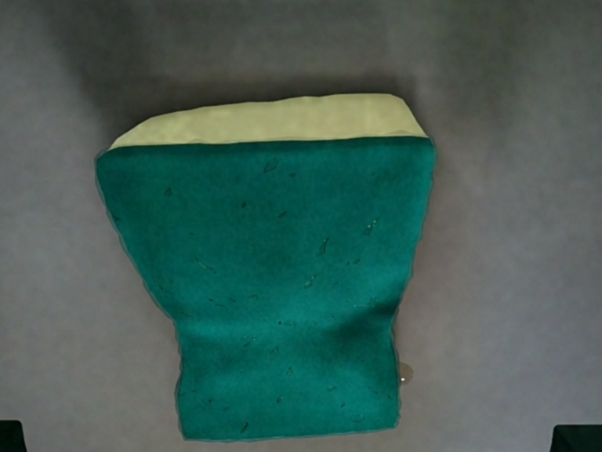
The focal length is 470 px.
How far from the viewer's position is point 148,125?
109 mm

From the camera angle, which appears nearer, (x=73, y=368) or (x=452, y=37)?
(x=452, y=37)

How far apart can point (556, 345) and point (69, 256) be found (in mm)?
167

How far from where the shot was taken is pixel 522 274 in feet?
0.491

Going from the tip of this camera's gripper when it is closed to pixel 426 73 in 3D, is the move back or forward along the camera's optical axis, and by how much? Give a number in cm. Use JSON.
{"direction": "forward", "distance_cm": 3.8}

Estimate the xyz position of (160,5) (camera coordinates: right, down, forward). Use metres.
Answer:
(-0.030, -0.048, 0.102)

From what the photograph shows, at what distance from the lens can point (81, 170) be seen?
0.126m

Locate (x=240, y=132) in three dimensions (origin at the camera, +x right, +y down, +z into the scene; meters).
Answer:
(-0.013, -0.020, 0.102)

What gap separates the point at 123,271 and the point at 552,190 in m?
0.128

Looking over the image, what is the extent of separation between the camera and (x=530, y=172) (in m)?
0.128

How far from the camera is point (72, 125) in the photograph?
11.8 cm

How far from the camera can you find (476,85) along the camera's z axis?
11.4 centimetres

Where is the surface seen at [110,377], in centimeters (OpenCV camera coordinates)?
(-7.1, 5.6, 17.6)

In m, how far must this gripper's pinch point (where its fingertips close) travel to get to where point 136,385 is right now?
0.125

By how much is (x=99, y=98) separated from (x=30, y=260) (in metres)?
0.060

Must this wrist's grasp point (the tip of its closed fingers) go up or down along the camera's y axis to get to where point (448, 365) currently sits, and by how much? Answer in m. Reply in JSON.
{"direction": "down", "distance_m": 0.020}

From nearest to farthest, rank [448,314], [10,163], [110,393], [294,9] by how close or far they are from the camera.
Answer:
[294,9] < [10,163] < [448,314] < [110,393]

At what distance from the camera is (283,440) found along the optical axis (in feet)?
0.667

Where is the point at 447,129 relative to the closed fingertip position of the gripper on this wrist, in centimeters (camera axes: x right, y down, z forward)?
(3.9, -5.6, 4.6)

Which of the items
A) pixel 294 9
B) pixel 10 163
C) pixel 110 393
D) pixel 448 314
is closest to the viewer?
pixel 294 9

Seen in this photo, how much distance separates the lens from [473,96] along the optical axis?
11.6 cm

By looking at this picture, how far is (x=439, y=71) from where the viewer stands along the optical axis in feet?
0.367

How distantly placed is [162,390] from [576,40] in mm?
173

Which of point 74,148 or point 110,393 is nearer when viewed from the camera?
point 74,148

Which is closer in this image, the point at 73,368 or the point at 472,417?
the point at 73,368

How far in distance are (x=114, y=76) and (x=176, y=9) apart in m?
0.022

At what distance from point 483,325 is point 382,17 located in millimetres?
109
